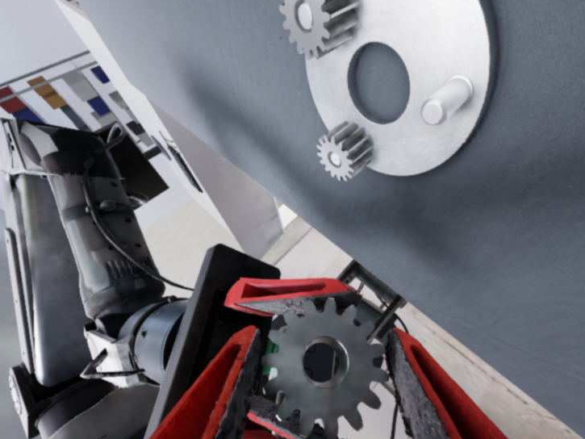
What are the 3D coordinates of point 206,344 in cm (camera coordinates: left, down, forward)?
(4.2, 6.6, 12.9)

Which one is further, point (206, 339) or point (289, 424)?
point (206, 339)

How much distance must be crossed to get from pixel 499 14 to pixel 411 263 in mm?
224

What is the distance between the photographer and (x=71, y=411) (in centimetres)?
36.1

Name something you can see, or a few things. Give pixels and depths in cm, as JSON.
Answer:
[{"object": "silver gear", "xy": [289, 355], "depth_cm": 8.0}, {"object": "silver carrier plate", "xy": [453, 88], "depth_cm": 12.8}]

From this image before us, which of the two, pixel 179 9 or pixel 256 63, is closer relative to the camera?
pixel 256 63

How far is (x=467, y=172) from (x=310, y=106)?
153 mm

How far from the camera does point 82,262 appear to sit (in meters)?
0.244

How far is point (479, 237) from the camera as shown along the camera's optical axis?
0.187m

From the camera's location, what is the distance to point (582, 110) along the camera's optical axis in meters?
0.108

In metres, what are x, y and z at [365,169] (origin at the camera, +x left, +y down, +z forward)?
(-0.074, -0.046, 0.245)

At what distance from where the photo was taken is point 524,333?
20.7 cm

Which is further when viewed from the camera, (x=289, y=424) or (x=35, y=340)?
(x=35, y=340)

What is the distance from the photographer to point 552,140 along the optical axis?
122mm

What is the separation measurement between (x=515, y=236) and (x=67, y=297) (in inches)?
20.85

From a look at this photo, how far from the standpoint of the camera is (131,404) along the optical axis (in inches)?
14.64

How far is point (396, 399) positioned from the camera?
68 millimetres

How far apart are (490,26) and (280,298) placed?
15.6cm
